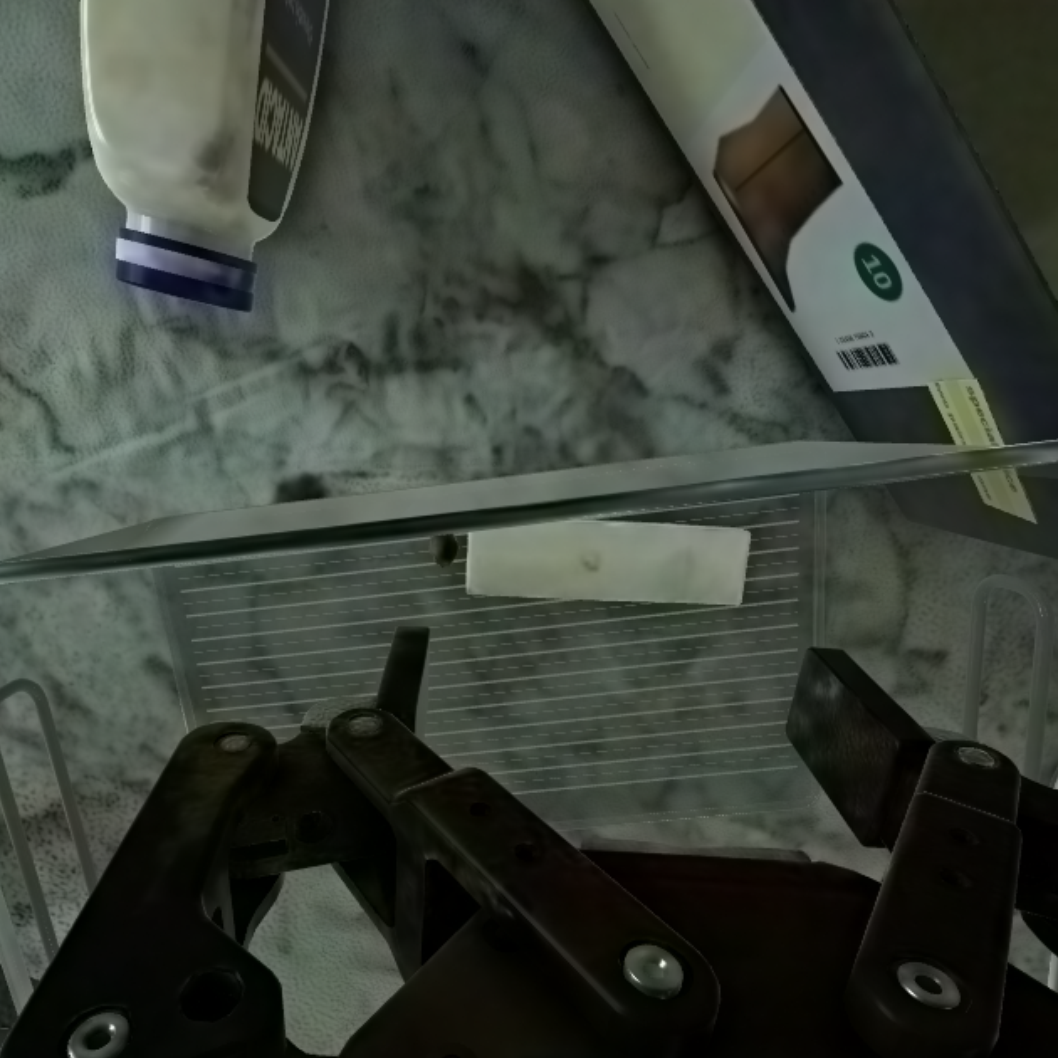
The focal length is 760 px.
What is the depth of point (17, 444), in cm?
27.2
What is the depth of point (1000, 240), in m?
0.143
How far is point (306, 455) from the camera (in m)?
0.270
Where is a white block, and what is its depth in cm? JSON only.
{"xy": [573, 571], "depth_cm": 26.0}
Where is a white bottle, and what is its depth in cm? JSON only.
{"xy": [167, 123], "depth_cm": 18.5}
